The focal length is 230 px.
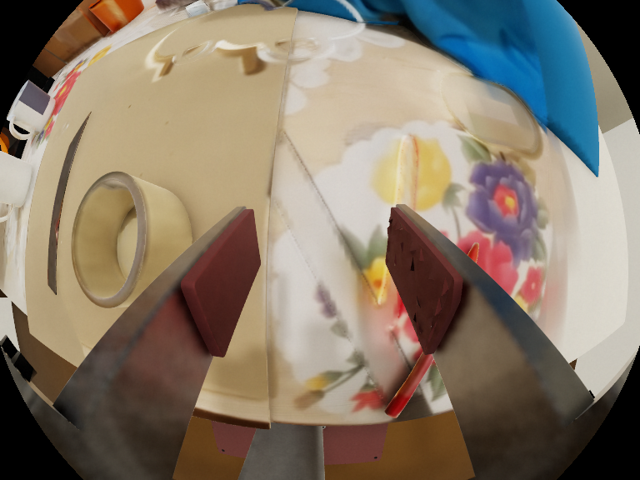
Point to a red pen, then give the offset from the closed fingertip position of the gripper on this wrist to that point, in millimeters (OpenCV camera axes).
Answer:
[417,377], offset (70, 101, 59)

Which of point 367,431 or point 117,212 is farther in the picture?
point 367,431

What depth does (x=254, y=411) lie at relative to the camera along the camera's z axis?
0.139 metres

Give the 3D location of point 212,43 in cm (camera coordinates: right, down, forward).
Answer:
(-12.1, -21.9, 17.4)

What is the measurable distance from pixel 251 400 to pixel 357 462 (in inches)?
30.70

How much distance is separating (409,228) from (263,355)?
13.6cm

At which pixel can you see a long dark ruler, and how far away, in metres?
(62,190), 0.152 metres

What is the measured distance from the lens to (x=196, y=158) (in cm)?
15.8

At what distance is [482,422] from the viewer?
0.071ft

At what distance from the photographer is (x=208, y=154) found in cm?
15.9

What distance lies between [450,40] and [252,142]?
0.252 m

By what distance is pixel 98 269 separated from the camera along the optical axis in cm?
12.0

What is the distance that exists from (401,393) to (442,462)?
1.568 metres

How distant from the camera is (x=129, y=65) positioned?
17.3 centimetres

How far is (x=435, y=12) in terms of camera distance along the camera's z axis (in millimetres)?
146

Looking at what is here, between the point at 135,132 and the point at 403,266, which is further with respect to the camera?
the point at 135,132

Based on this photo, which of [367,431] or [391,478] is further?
[391,478]

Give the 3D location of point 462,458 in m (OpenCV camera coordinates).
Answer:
(0.906, 1.395, 0.797)

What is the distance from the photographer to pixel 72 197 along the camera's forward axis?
0.153 m
